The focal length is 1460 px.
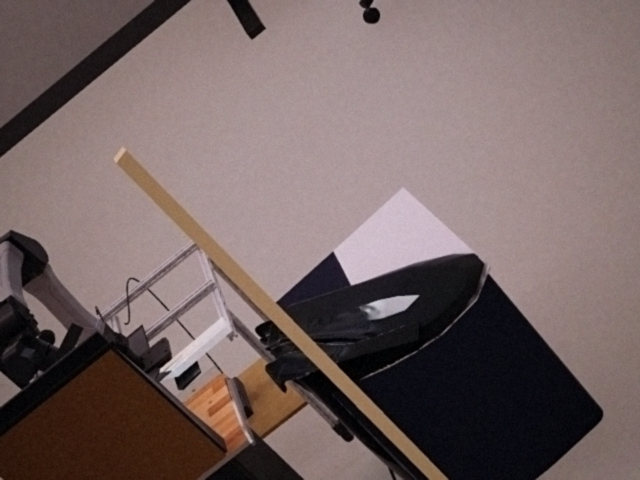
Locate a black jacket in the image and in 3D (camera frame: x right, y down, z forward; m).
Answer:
(355, 315), at (0.072, 0.153, 2.958)

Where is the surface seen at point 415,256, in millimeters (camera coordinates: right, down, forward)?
(200, 35, 3058)

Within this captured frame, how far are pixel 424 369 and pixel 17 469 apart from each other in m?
0.823

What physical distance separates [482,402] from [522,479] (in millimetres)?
231

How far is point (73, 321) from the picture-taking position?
10.293 ft

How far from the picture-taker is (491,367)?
117.30 inches

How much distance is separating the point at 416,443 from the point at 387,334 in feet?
0.995

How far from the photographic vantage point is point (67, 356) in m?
2.714

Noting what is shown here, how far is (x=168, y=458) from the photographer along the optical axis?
2875 millimetres

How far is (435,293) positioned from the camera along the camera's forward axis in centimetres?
288.1

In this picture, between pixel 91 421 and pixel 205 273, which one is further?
pixel 205 273

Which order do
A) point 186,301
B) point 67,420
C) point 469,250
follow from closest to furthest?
point 67,420
point 469,250
point 186,301

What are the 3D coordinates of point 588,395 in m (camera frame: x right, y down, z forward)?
(0.571, 0.331, 3.104)

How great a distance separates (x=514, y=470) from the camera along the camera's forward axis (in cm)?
310.1

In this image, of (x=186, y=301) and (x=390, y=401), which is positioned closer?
(x=390, y=401)

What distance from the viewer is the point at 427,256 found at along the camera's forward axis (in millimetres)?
3032

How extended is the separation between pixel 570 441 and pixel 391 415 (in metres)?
0.413

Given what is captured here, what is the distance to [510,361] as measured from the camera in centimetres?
299.0
